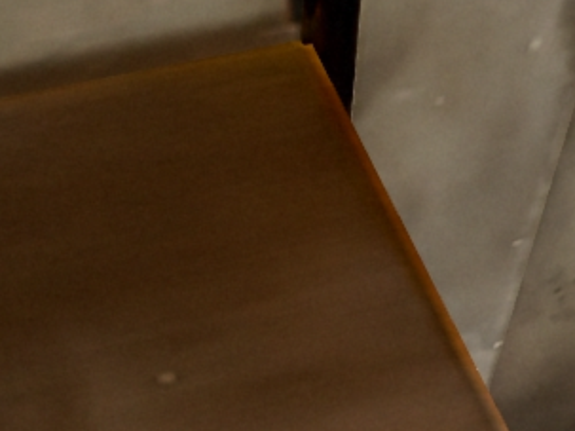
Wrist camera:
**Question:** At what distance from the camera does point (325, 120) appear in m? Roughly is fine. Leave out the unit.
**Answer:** 0.46

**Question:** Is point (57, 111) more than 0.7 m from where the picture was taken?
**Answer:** No

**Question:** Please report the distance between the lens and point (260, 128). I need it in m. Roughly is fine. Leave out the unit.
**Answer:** 0.46

